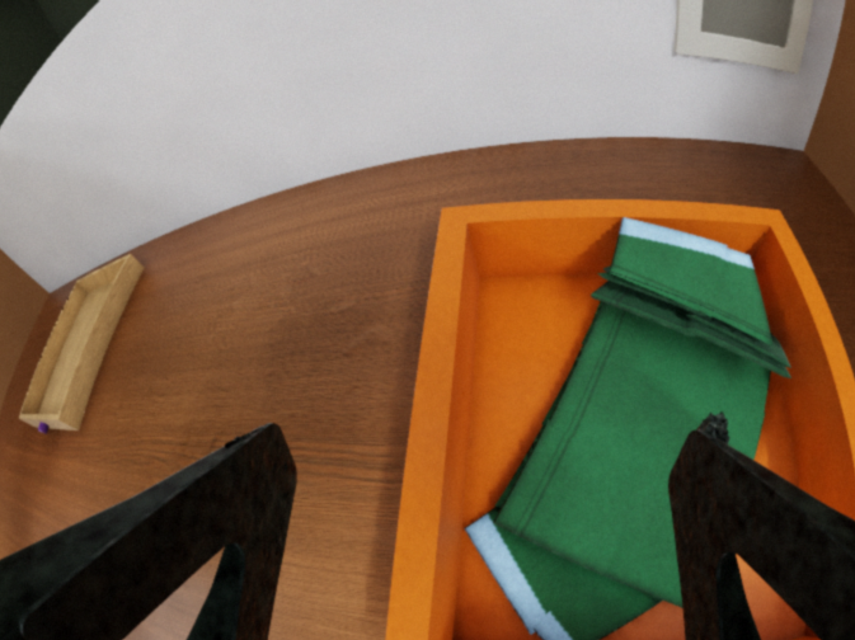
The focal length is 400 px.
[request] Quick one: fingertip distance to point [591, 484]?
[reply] ~189 millimeters.
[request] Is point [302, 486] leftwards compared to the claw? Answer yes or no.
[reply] Yes.
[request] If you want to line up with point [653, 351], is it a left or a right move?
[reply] Right.
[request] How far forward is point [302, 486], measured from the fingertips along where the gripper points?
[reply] ~128 millimeters.
